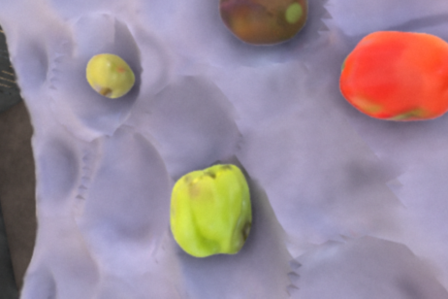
Seen from the wrist camera, the lime green pepper located at (204, 224) sits off the gripper axis vertically, at 0.088 m down.
Depth-wise, along the approach, the red pepper located at (419, 69) lies in front of the fingers by 0.061 m.
The distance separating the yellow pepper located at (115, 81) from the fingertips is 0.165 m.
The lateral correction needed for the red pepper located at (419, 69) is to the right.
The side of the gripper that the brownish-purple oval fruit located at (270, 2) is on is the right.
